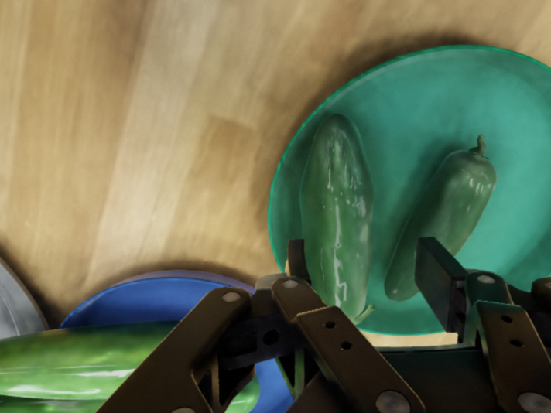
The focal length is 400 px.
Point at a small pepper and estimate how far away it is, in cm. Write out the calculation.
Pixel: (443, 212)
Edges: (415, 204), (468, 237)
Apparent size = √((468 − 415)² + (237 − 204)²) = 62 px
True size ≈ 3.3 cm
Depth = focal length × true size / apparent size = 400 × 3.3 / 62 = 21.3 cm
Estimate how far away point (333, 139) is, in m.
0.190
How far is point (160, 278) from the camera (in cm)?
23.9
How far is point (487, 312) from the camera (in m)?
0.098
